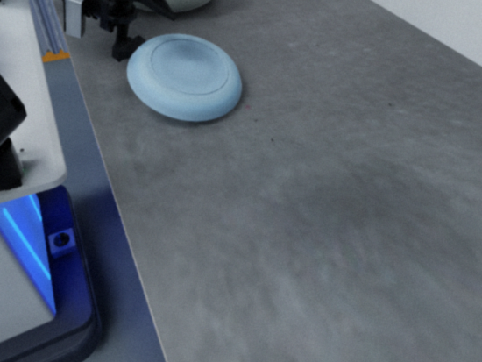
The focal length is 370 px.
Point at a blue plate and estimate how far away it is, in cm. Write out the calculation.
Location: (205, 86)
Opposite edges: (127, 63), (241, 91)
Size in pixels = √((241 − 127)² + (91 − 63)²) = 117 px
True size ≈ 19.0 cm
Depth = focal length × true size ÷ size in pixels = 370 × 19.0 ÷ 117 = 60.1 cm
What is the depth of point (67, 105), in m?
1.757
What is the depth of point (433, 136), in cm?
61.1
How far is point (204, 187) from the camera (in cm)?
50.3
